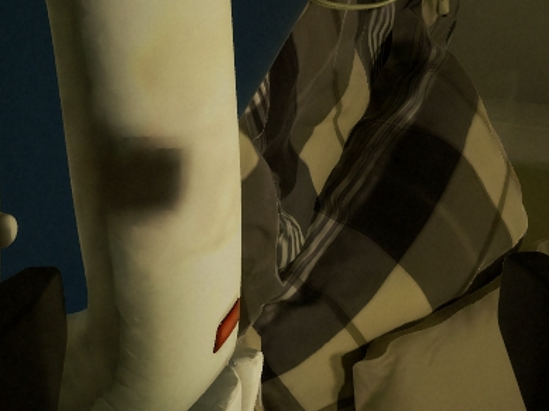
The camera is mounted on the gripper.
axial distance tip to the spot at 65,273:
8.3 inches
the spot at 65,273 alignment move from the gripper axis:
Left by 2.7 inches and down by 4.1 inches
